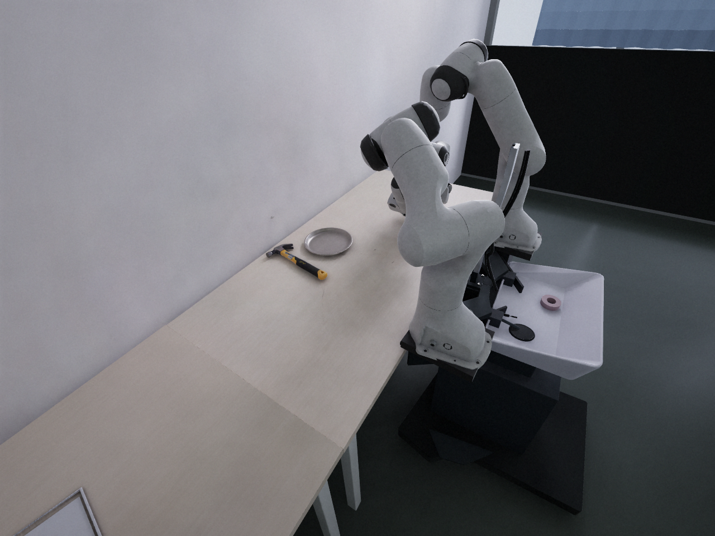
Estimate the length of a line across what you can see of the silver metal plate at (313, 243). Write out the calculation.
Physical size: about 20.3 cm
Opposite edges: (303, 241), (352, 241)
Apparent size = 352 - 303 = 49 px
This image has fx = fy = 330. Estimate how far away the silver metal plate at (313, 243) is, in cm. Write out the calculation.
Depth = focal length * physical size / apparent size = 330 * 20.3 / 49 = 136.7 cm
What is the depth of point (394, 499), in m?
1.32
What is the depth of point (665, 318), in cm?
199.8
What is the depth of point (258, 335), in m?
1.03
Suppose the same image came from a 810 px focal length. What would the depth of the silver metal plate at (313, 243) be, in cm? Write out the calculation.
Depth = focal length * physical size / apparent size = 810 * 20.3 / 49 = 335.6 cm
